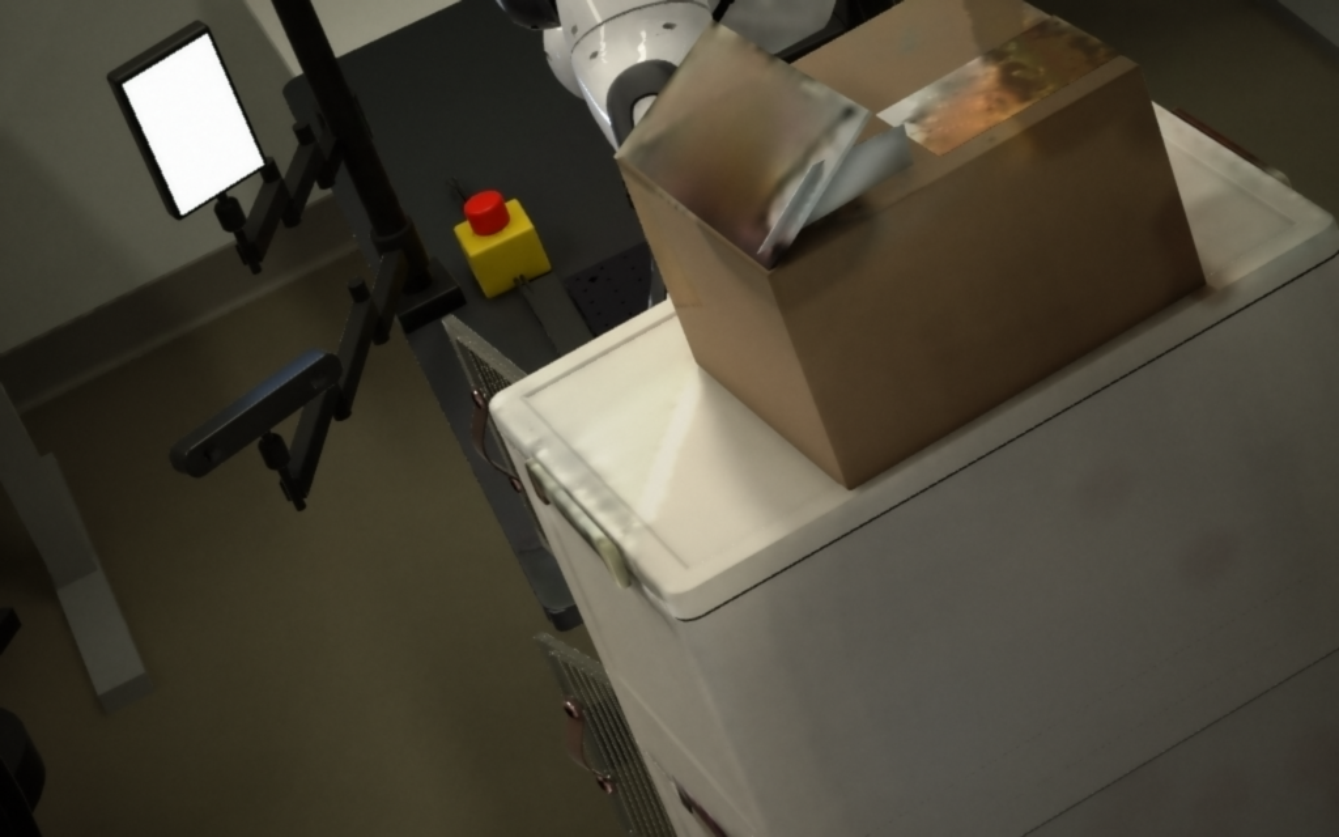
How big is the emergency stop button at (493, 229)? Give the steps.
Physical size ≈ 9.0 cm
Endpoints: (477, 195), (516, 278)
Size in the image = √((516 - 477)² + (278 - 195)²) = 92 px
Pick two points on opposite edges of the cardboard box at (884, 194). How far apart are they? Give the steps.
Physical size ≈ 32.3 cm
Endpoints: (677, 315), (1124, 56)
Size in the image = √((1124 - 677)² + (315 - 56)²) = 517 px
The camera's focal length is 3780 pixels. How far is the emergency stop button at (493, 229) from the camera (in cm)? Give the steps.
Depth = focal length × physical size / size in the image = 3780 × 9.0 / 92 = 369.8 cm
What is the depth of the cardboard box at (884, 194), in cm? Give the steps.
Depth = focal length × physical size / size in the image = 3780 × 32.3 / 517 = 236.2 cm
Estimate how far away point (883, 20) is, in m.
2.333
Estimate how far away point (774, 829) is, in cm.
228.1
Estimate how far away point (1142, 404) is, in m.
2.262
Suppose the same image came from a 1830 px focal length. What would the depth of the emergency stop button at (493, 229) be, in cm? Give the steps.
Depth = focal length × physical size / size in the image = 1830 × 9.0 / 92 = 179.0 cm
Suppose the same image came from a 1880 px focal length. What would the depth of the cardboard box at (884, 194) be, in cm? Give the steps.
Depth = focal length × physical size / size in the image = 1880 × 32.3 / 517 = 117.5 cm
